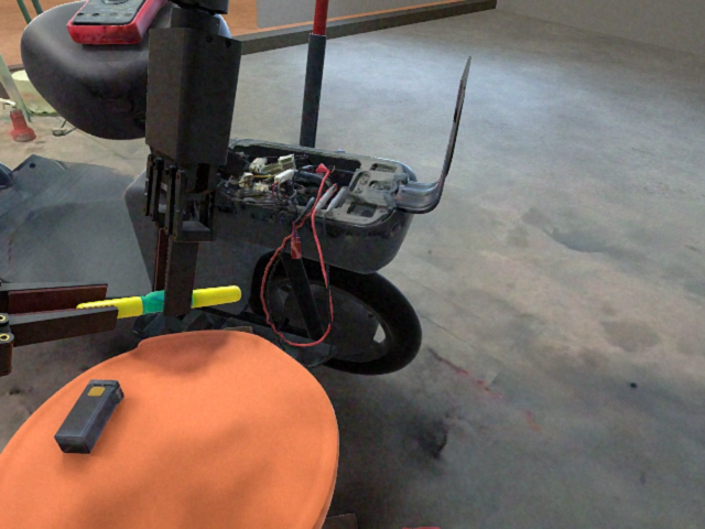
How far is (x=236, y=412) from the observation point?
1.671ft

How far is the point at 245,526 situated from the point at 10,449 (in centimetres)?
23.9

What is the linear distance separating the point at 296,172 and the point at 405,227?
18.4 cm

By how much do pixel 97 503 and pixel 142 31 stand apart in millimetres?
533

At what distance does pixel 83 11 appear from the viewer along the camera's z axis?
0.623 meters

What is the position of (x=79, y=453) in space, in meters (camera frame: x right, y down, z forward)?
(-0.250, 0.173, 0.462)

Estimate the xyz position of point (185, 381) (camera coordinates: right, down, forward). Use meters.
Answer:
(-0.178, 0.125, 0.536)

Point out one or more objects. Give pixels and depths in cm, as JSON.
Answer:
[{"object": "dark bent panel", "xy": [426, 198], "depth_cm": 69.3}, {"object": "small dark grey box", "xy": [101, 395], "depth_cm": 48.8}, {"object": "scooter wiring", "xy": [256, 195], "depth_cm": 74.0}]

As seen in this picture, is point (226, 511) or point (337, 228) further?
point (337, 228)

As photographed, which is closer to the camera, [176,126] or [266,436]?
[176,126]

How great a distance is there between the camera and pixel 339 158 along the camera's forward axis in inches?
30.96

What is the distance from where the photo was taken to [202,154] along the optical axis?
0.384 meters

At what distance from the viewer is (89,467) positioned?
45.2cm

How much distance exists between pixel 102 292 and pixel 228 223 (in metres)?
0.357

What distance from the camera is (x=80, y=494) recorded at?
43.4cm

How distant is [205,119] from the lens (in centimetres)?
37.6

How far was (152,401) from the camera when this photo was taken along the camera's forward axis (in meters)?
0.513

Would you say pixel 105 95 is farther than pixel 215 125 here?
Yes
